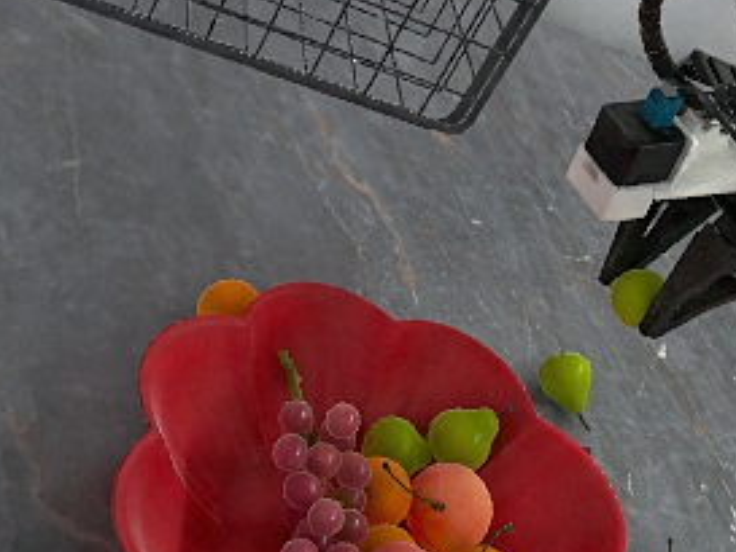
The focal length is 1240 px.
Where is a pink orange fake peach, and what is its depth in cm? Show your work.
Pixel: (448, 512)
Edge pixels: (428, 465), (465, 549)
Size in the image = sqrt((465 - 428)^2 + (549 - 465)^2) = 92 px
Physical size: about 4.1 cm
Depth = focal length * physical size / size in the image = 1240 * 4.1 / 92 = 55.3 cm
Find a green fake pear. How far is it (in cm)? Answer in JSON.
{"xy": [562, 375], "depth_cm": 71.1}
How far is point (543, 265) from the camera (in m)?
0.834
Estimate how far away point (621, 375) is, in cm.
78.1
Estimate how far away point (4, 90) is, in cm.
70.1
